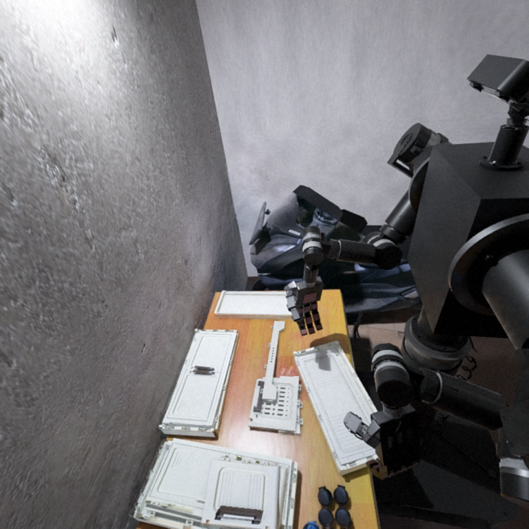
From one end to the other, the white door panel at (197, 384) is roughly 0.44 meters.
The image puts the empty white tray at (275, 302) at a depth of 1.64 meters.
